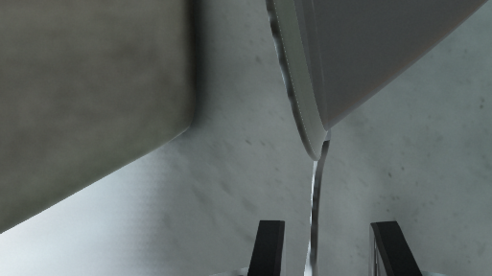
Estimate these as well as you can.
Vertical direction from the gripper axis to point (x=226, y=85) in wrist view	Up
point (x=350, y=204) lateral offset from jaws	Right: 0.9 cm
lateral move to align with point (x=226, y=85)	Left: 3.5 cm
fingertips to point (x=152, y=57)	Left: 5.9 cm, up: 5.0 cm and forward: 5.4 cm
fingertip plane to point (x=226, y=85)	6.8 cm
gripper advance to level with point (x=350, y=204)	3.8 cm
